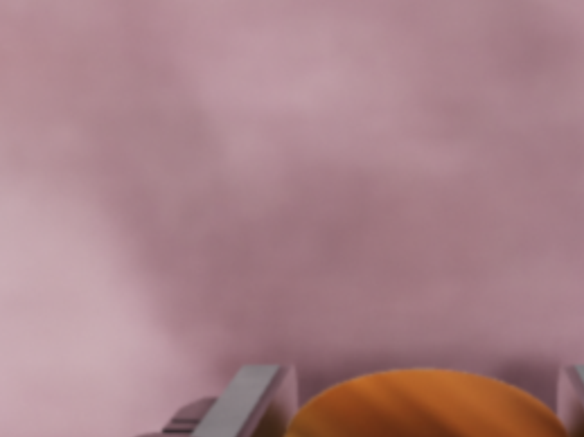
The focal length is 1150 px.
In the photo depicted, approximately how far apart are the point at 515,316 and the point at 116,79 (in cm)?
6.6

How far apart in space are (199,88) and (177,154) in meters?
0.010

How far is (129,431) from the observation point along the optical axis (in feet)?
0.590

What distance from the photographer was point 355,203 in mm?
164

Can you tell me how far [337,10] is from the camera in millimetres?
156

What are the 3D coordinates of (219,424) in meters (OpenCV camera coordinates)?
(-0.008, 0.023, 0.130)

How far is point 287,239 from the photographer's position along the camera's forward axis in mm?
167

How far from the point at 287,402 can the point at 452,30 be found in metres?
0.054

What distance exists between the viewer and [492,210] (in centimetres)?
16.1

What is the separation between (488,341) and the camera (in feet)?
0.549

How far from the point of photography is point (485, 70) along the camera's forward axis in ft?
0.509

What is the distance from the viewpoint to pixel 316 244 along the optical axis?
166mm

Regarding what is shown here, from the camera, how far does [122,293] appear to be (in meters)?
0.173

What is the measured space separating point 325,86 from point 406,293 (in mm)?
33

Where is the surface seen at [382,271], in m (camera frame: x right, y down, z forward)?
(0.013, 0.008, 0.166)

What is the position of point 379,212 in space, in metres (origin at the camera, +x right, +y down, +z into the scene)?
(0.013, -0.001, 0.164)
